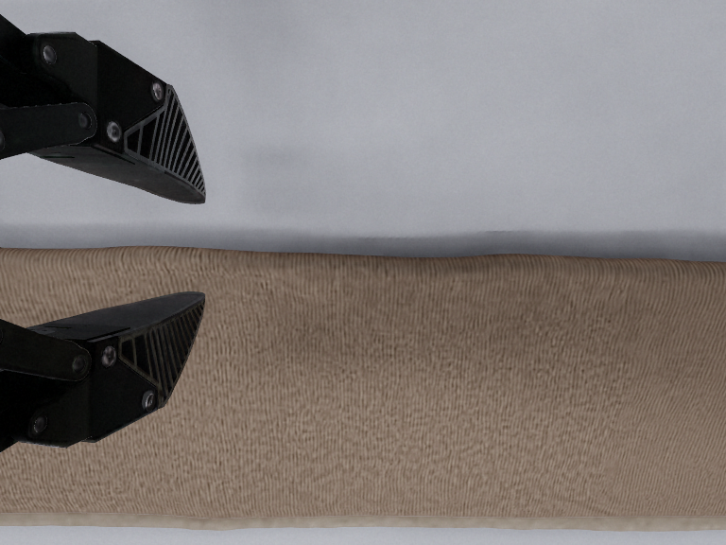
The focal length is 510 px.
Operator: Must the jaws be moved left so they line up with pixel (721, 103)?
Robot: no
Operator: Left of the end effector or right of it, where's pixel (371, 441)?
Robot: right
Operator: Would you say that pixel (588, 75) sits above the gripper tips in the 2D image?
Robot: yes
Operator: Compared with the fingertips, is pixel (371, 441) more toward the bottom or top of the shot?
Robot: bottom
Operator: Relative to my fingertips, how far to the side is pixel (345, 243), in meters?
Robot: 0.052 m to the right
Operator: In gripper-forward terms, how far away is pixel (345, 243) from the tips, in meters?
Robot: 0.048 m
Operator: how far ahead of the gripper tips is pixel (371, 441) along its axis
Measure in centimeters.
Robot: 7.6 cm
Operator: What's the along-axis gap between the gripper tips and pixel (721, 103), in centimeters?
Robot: 5.4 cm
